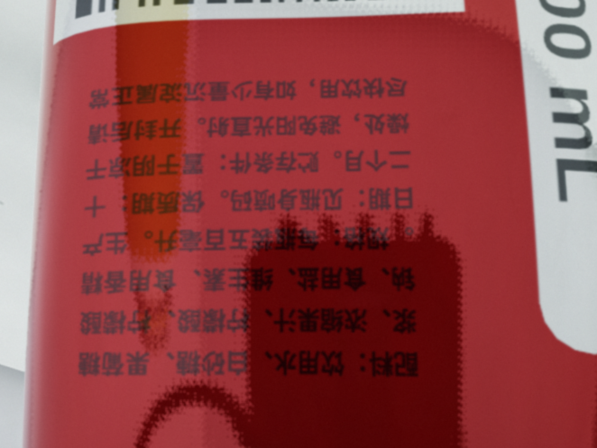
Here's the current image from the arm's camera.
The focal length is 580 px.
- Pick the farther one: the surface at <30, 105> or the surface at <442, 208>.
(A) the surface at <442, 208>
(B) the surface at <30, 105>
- B
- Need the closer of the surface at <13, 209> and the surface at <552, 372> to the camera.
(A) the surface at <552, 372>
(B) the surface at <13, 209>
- A
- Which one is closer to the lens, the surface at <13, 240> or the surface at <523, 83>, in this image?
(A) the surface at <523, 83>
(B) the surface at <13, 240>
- A
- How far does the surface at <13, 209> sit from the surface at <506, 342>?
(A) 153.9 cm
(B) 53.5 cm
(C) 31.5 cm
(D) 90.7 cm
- C
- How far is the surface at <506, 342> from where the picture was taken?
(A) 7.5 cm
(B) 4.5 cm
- B
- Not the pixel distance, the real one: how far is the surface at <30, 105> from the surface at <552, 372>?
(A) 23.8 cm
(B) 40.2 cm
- A
